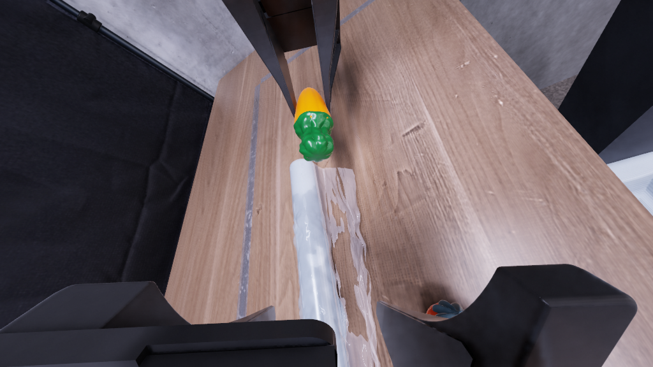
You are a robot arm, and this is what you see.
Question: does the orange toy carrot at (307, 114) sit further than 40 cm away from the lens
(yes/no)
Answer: no

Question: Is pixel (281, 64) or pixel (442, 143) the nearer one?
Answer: pixel (281, 64)

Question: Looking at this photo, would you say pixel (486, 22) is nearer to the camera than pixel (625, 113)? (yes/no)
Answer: no

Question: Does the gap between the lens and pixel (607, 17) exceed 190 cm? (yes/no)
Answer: no

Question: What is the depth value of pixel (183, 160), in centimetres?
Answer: 62.2

